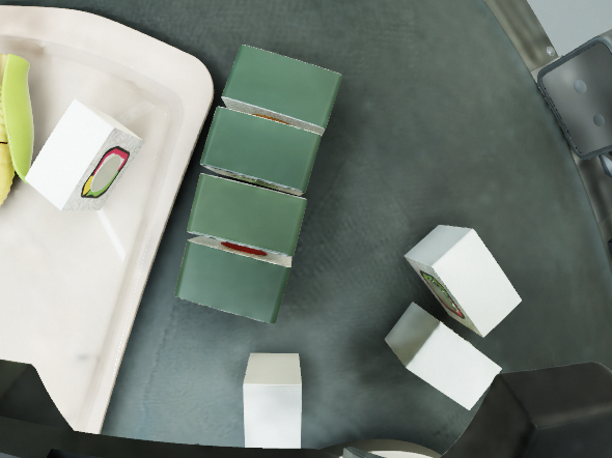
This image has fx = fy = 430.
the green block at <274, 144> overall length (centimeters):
3.7
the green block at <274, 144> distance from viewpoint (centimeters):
14.1
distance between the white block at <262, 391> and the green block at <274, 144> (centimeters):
8.7
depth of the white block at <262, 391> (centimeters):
14.9
